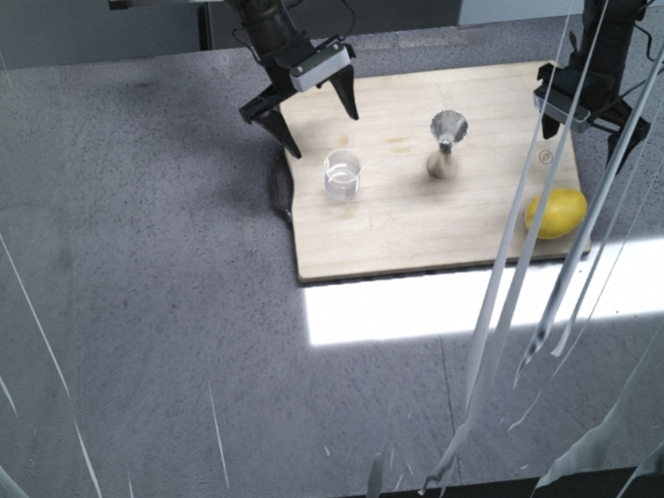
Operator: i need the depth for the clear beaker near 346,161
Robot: 2.27 metres.
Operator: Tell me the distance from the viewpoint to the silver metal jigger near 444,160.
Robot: 2.27 metres.
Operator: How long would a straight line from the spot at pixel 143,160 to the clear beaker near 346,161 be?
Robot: 0.27 metres.
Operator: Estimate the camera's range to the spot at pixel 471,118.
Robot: 2.33 metres.
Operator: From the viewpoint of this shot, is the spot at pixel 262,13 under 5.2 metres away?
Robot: Yes.
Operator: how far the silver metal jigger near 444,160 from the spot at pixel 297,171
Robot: 0.19 metres.
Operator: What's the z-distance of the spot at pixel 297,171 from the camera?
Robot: 2.30 metres.
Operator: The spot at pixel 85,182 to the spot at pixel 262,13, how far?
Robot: 0.36 metres.
